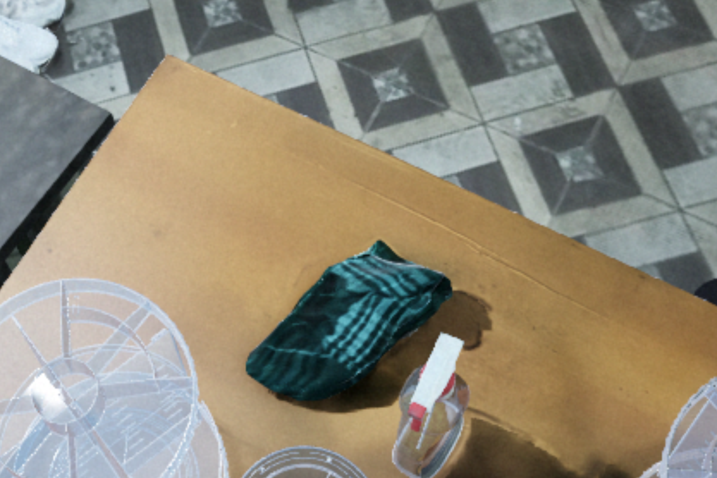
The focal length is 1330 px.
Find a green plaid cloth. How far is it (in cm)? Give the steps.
Pixel: (373, 286)
Edges: (278, 393), (410, 261)
Apparent span = √((410 - 278)² + (393 - 261)²) = 187 px
Real span ≈ 21.1 cm
Distance from the camera = focal length × real span / apparent span = 1330 × 21.1 / 187 = 150.1 cm
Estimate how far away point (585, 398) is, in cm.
145.2
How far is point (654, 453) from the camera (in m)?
1.415
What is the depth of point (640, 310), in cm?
149.9
